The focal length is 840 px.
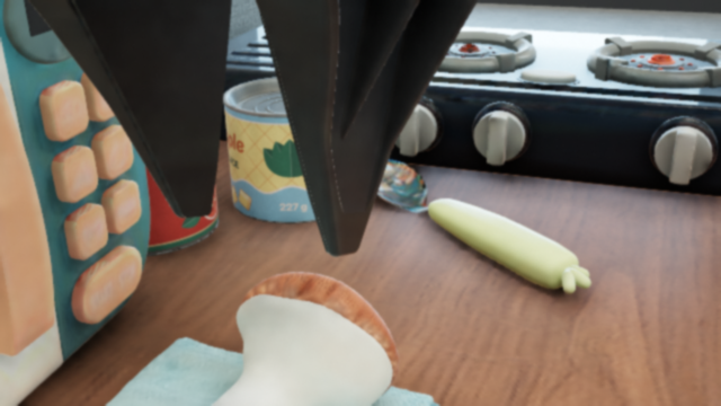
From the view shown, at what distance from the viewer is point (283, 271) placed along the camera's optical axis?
36.3 cm

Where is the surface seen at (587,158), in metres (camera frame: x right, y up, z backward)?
(0.119, 0.023, -0.439)

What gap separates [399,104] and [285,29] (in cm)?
5.3

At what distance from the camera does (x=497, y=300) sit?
0.336 m

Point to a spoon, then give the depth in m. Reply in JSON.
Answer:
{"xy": [512, 252], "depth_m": 0.349}

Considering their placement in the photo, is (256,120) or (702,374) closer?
(702,374)

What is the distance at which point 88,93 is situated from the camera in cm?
28.7

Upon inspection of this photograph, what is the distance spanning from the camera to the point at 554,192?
436mm

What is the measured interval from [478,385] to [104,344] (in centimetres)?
13.9

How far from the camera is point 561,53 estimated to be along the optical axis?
0.512 metres

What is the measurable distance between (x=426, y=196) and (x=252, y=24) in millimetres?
282

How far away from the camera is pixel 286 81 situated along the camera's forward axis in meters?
0.162

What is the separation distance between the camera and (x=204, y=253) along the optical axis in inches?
14.98

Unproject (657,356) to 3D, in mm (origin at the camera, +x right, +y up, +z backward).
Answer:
(105, -55, -298)

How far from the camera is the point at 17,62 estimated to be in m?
0.258

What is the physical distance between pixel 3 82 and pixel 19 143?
0.081 feet

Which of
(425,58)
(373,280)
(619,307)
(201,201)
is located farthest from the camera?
(373,280)

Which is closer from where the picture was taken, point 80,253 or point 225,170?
point 80,253
